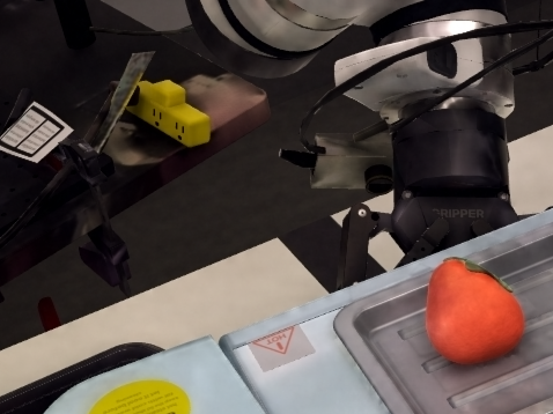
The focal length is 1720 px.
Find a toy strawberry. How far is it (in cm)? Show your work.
Location: (489, 309)
Edges: (474, 262), (474, 362)
Apparent size = 362 - 262 = 100 px
Physical size ~ 5.7 cm
Depth = focal length * physical size / apparent size = 1720 * 5.7 / 100 = 98.0 cm
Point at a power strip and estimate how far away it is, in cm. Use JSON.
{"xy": [154, 109], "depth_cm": 157.6}
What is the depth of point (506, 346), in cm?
97.5
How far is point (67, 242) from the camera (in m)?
1.524
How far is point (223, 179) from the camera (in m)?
2.884
